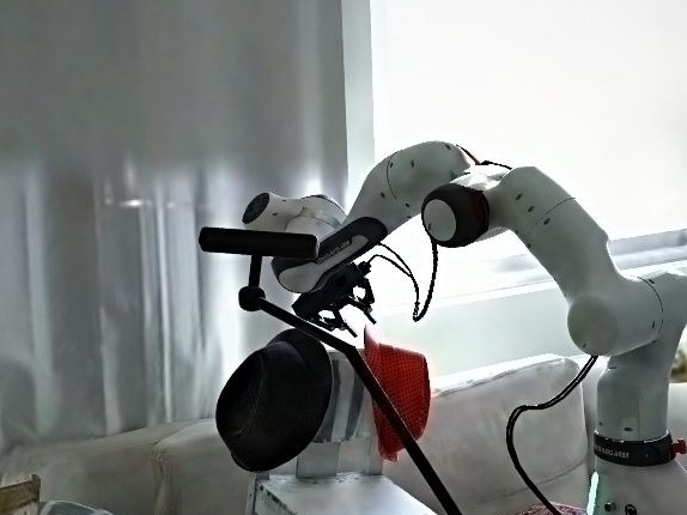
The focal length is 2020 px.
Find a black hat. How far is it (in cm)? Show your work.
Position in the image: (274, 417)
Edges: (229, 450), (327, 351)
Apparent size = sqrt((327 - 229)^2 + (450 - 351)^2) = 139 px
Real size: about 25.4 cm
Depth = focal length * real size / apparent size = 2020 * 25.4 / 139 = 369.1 cm
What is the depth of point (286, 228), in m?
3.555
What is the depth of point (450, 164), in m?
3.266
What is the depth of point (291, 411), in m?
3.632
